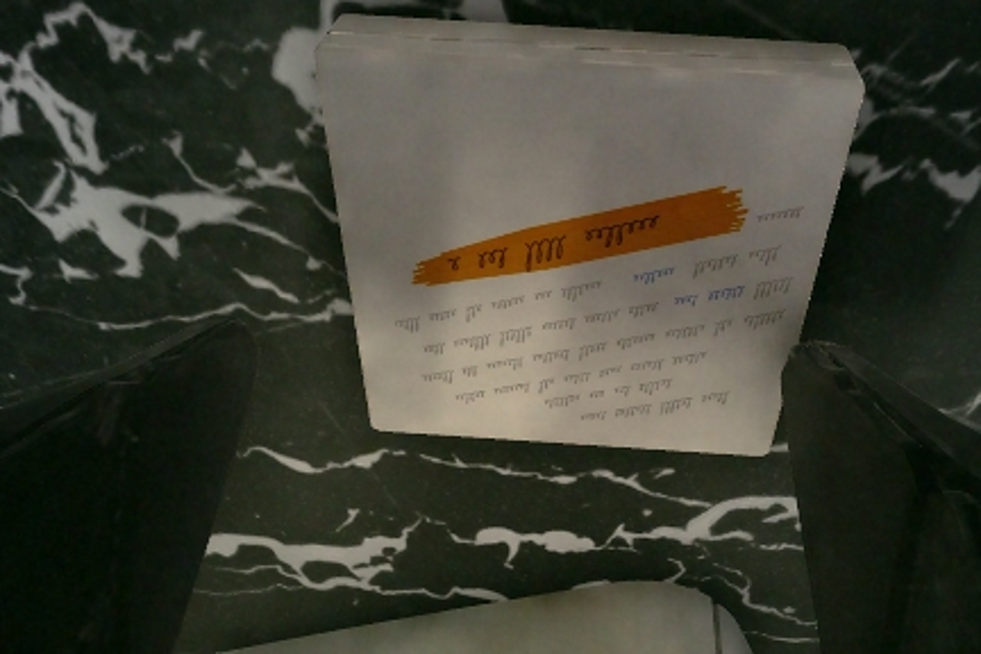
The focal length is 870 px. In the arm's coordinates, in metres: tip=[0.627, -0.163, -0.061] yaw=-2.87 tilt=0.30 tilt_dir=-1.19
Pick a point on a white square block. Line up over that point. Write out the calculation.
White square block: at (646, 250)
Going straight down, the gripper lands at: (533, 287)
Offset right in the image: about 0.019 m
Offset up in the image: about 0.008 m
Image right, in the arm's axes = (cos(yaw), sin(yaw)) = (cos(-2.87), sin(-2.87)) = (-0.963, -0.268)
Image up, in the arm's axes = (-sin(yaw), cos(yaw)) = (0.268, -0.963)
Move = offset right * image right + offset up * image up = 0.019 * (-0.963, -0.268) + 0.008 * (0.268, -0.963) = (-0.016, -0.013) m
New position = tip + move = (0.627, -0.163) + (-0.016, -0.013) = (0.611, -0.176) m
Length of the move = sqrt((-0.016)^2 + (-0.013)^2) = 0.021 m
Lined up before moving (within 0.02 m)? 0.021 >= 0.02, so no
